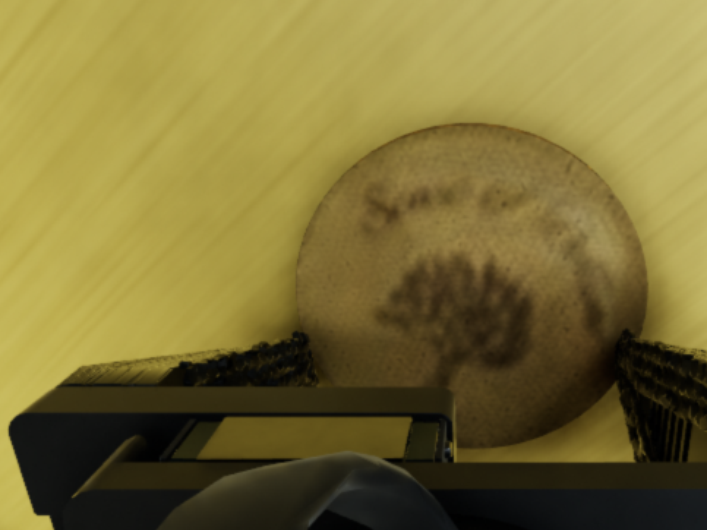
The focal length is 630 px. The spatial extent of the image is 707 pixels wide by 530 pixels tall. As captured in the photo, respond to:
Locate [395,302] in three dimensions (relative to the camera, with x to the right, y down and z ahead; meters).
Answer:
(0.013, 0.011, 0.183)

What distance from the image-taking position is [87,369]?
0.12m

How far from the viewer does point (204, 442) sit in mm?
99

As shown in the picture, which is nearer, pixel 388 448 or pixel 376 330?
pixel 388 448

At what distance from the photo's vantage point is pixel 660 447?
5.62 inches

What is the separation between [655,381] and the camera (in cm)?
13.6

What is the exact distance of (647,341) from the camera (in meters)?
0.14

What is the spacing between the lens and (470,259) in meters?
0.17

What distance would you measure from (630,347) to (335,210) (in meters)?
0.09

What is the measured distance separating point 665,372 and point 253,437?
3.54 inches

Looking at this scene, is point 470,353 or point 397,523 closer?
point 397,523

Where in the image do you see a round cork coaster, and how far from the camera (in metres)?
(407, 295), 0.181 metres

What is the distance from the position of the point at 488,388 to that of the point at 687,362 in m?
0.08

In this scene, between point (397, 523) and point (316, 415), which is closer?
point (397, 523)

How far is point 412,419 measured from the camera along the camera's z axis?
0.322 ft

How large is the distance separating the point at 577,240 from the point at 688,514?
0.10 metres

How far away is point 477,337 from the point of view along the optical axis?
182 millimetres

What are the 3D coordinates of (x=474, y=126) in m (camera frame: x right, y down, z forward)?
(0.032, -0.036, 0.161)
